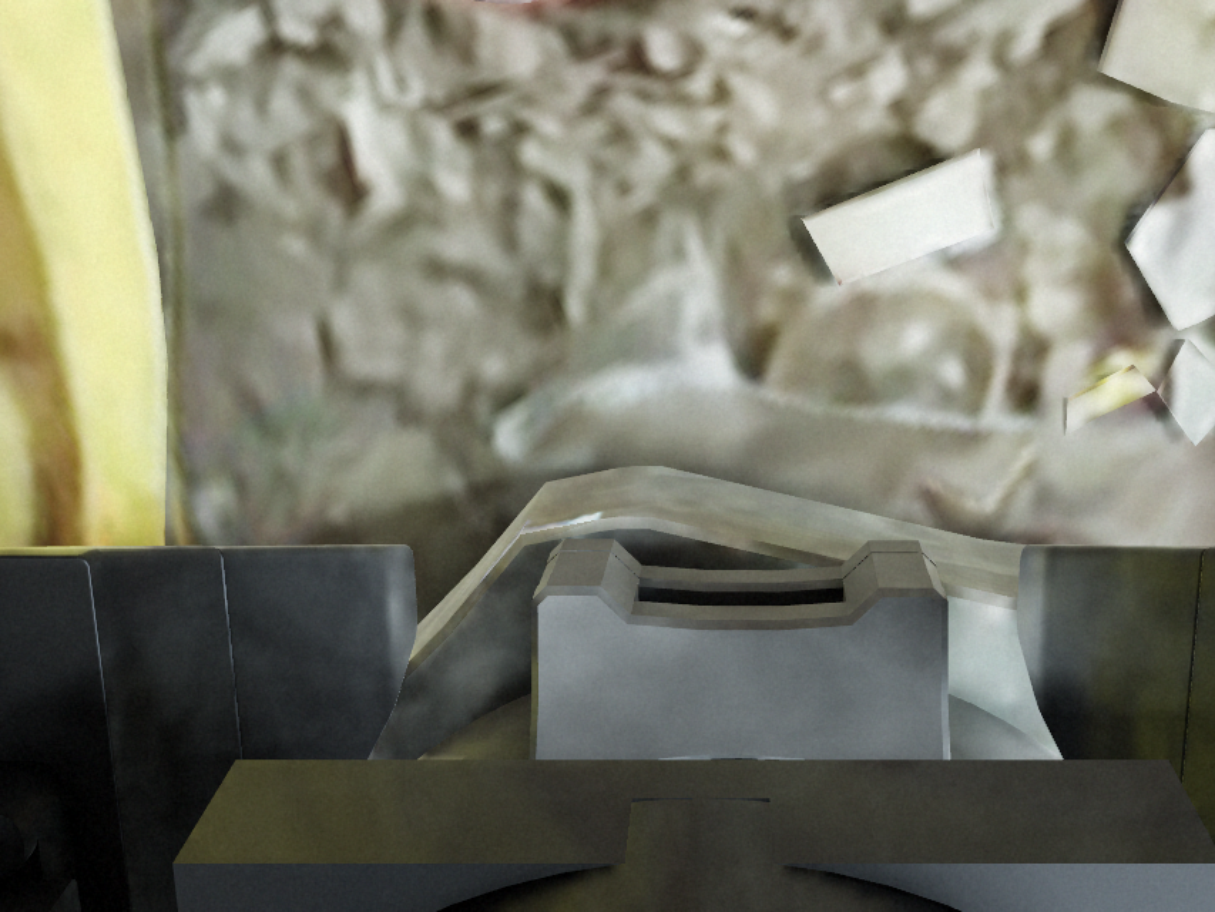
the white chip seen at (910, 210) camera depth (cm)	22.3
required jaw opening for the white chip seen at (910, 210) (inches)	0.4
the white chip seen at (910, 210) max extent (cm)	2.4
